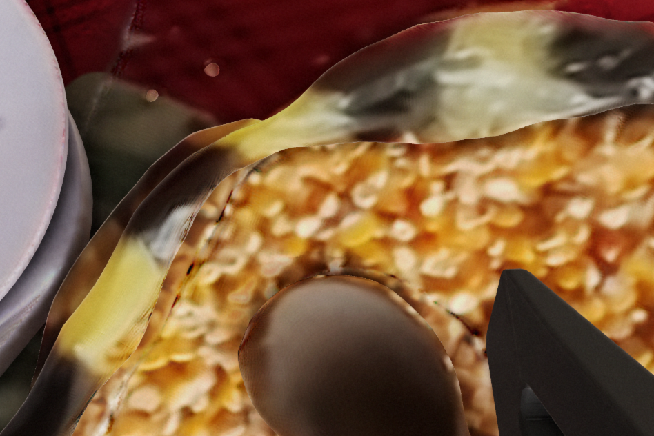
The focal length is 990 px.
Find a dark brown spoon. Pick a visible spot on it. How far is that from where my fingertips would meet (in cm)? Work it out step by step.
Where the fingertips would meet: at (187, 309), depth: about 13.1 cm
Dark brown spoon: at (357, 376), depth: about 27.2 cm
Ahead = object depth - fingertip depth = 27.2 - 13.1 = 14.1 cm
Right of the fingertips: about 4.3 cm
Down from the fingertips: about 4.2 cm
Total distance = sqrt(ahead^2 + right^2 + down^2) = sqrt(14.1^2 + 4.3^2 + 4.2^2) = 15.3 cm
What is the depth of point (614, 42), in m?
0.256
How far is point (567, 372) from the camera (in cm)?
10.3
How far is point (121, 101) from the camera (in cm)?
33.1
